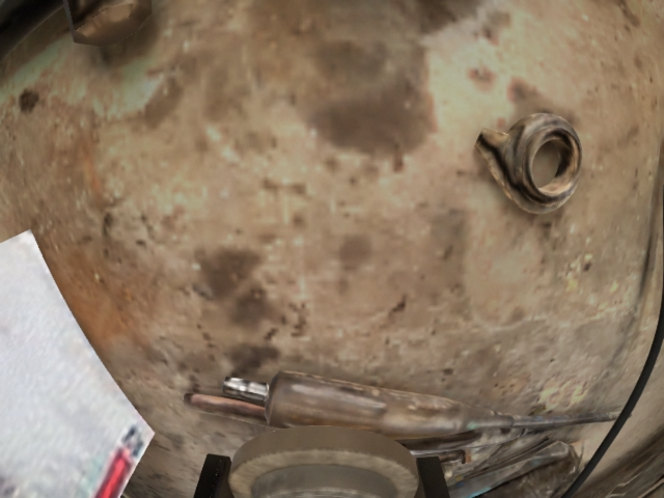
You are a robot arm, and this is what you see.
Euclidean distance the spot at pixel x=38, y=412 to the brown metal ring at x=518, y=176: 27 cm.
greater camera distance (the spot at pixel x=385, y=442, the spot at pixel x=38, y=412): The spot at pixel x=38, y=412.
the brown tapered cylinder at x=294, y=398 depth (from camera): 15 cm.
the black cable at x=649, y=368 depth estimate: 14 cm.
